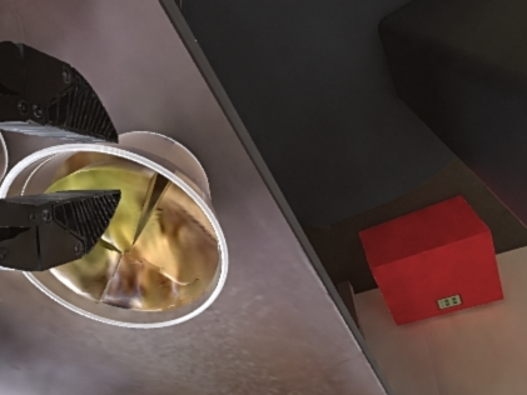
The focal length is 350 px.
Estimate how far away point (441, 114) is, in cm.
43.7
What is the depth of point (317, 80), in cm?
65.7
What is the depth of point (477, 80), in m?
0.302
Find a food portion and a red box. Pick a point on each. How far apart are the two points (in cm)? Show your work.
Food portion: pixel (144, 289), depth ≈ 24.5 cm
Red box: pixel (414, 254), depth ≈ 98.0 cm
Gap in the image plane ≈ 56.5 cm
Depth gap = 98.0 - 24.5 = 73.5 cm
Distance = sqrt(gap in the image plane^2 + depth gap^2) = sqrt(56.5^2 + 73.5^2) = 92.7 cm
